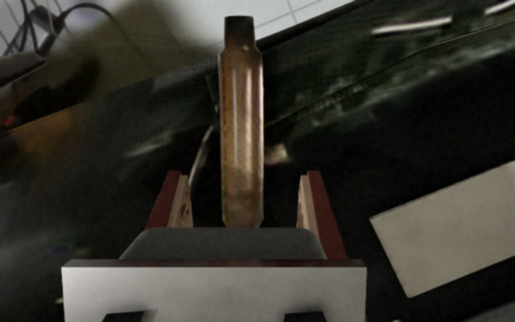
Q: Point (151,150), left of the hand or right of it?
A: Point (151,150)? left.
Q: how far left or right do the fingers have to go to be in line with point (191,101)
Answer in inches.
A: I'd say 0.9 in to the left.
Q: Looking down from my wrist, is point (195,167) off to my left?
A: Yes
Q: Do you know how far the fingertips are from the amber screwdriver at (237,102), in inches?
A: Close to 1.2 in.
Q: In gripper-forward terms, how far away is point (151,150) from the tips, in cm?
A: Around 3.1 cm forward.
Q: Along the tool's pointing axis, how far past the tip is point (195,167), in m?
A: Roughly 0.024 m.
